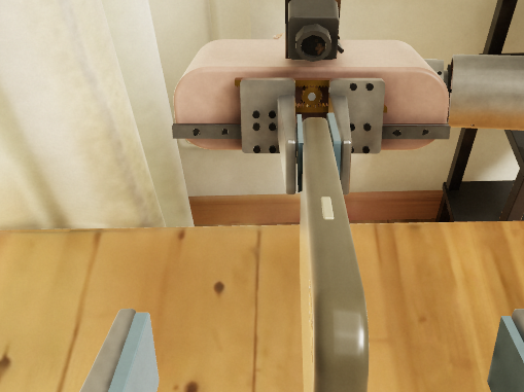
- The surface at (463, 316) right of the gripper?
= Yes
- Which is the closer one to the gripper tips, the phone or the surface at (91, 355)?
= phone
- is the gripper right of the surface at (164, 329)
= Yes
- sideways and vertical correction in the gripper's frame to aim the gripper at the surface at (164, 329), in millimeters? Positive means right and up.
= -112, -238
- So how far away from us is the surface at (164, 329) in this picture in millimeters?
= 505
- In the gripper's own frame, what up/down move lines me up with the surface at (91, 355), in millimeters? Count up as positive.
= -246
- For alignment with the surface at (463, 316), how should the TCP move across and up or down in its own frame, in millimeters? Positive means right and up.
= 141, -234
